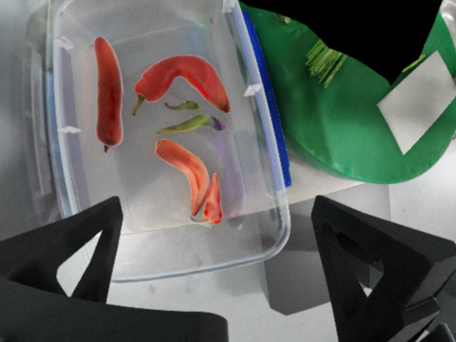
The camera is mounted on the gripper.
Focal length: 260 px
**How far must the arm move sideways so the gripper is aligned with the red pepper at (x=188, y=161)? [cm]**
left: 3.1 centimetres

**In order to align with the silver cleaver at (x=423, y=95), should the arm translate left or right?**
right

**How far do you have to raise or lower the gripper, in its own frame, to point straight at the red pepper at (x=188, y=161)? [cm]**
down: 7.9 centimetres

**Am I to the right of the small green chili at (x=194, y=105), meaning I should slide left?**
yes

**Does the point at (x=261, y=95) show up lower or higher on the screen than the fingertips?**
higher

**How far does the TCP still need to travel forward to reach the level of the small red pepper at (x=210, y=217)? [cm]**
16.0 centimetres

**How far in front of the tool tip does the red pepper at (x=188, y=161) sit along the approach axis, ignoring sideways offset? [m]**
0.196 metres

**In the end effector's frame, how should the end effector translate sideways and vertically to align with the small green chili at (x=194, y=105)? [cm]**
left: 2.4 centimetres / down: 1.8 centimetres

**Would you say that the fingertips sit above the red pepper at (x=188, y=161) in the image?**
no

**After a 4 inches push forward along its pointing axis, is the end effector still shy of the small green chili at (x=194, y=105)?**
yes

